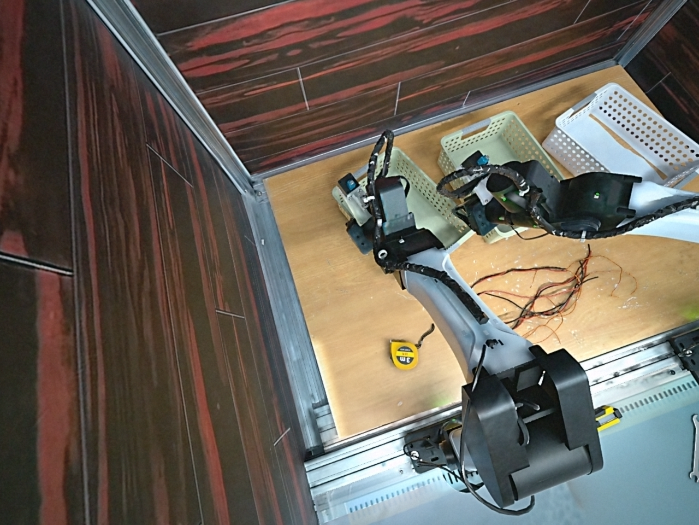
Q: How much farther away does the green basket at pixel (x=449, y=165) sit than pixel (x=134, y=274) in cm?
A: 43.1
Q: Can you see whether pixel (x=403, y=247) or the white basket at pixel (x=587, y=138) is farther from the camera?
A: white basket at pixel (x=587, y=138)
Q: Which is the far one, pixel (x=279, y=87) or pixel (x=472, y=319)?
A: pixel (x=279, y=87)
